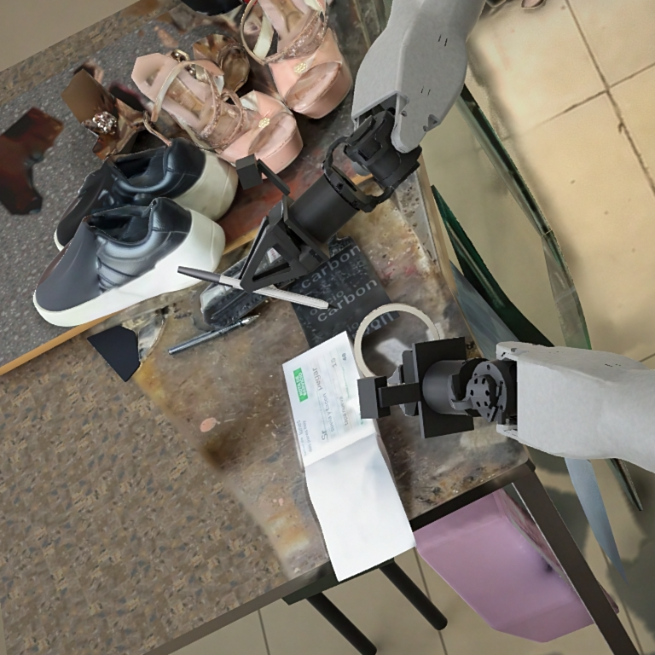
(1) Range to the pink platform sandals located at (255,125)?
Solution: 2.62 m
(2) How far away from the viewer does the open white receipt book located at (362,543) sit?
Solution: 2.26 m
(3) Estimate the camera's range to the pink platform sandal located at (302,69).
Solution: 2.59 m
(4) the flat black slab located at (123,349) or the white pen located at (288,296) nearer to camera
Solution: the white pen
(5) Which is more close to camera, the surface at (37,546) or the surface at (653,503)?
Solution: the surface at (37,546)
